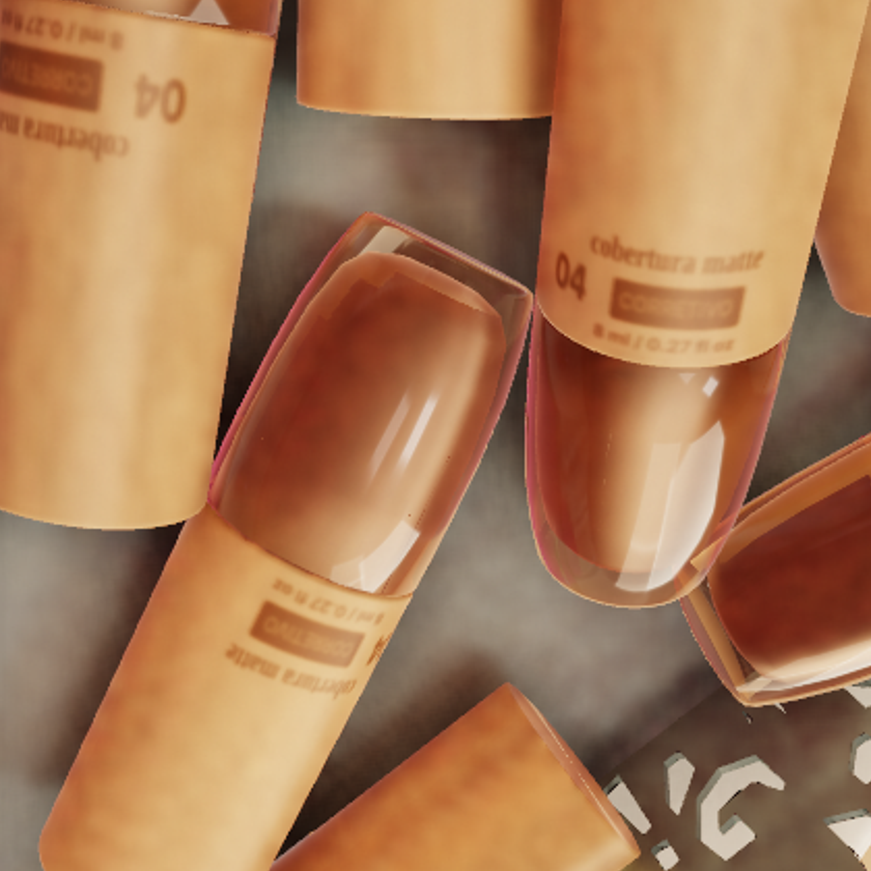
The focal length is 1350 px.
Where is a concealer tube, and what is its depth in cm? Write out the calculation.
Pixel: (336, 409)
Opposite edges: (294, 565), (453, 247)
Size in pixels = √((453 - 294)² + (565 - 247)²) = 356 px
Real size ≈ 3.7 cm
Depth = focal length × real size / size in pixels = 1350 × 3.7 / 356 = 14.0 cm
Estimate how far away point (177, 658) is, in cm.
15.1
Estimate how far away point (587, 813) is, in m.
0.16
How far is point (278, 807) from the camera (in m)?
0.16
